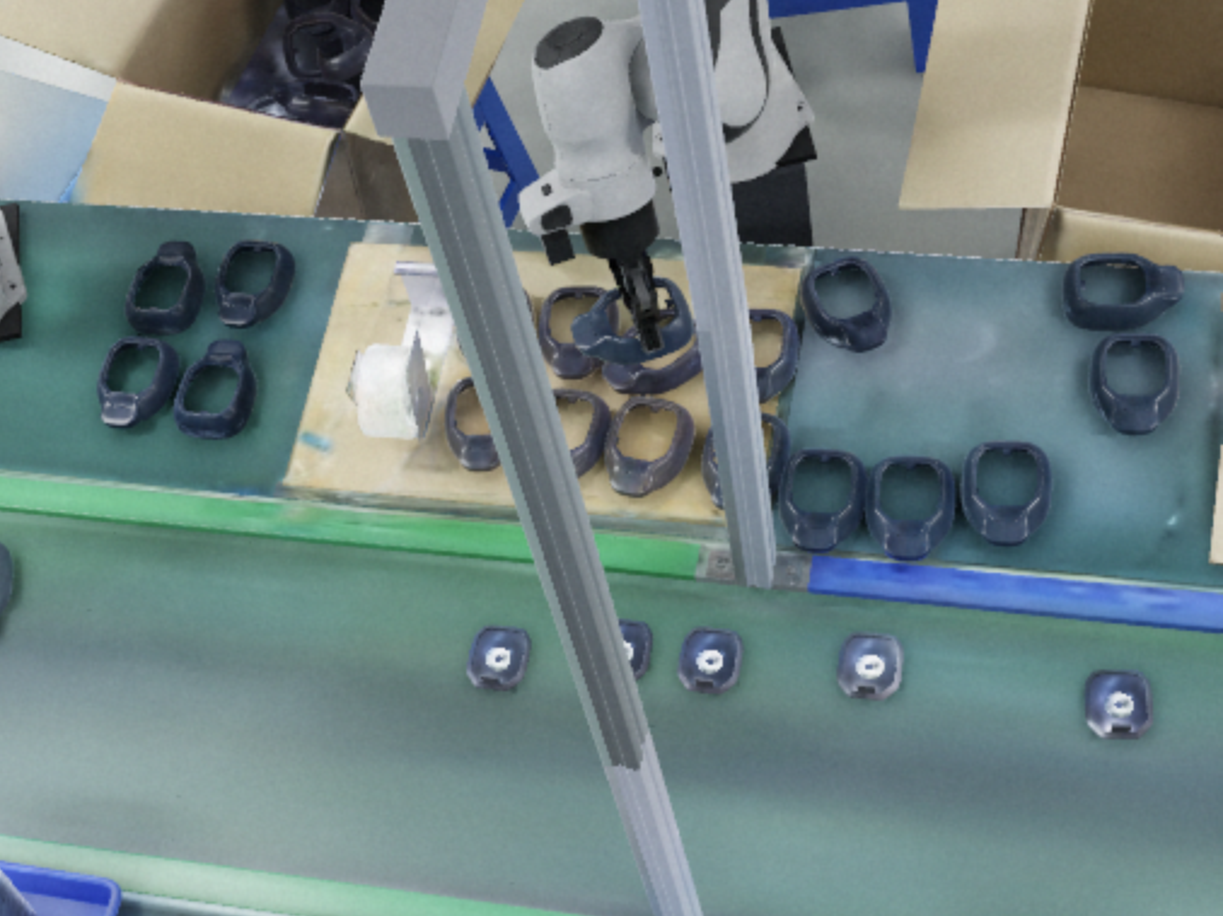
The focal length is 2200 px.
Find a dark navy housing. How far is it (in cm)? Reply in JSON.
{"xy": [1117, 407], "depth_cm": 223.3}
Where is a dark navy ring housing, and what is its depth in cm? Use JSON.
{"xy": [588, 448], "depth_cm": 232.8}
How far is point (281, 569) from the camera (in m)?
2.373
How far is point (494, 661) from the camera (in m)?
2.256
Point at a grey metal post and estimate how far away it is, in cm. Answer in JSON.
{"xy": [704, 206], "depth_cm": 170.6}
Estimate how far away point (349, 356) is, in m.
2.488
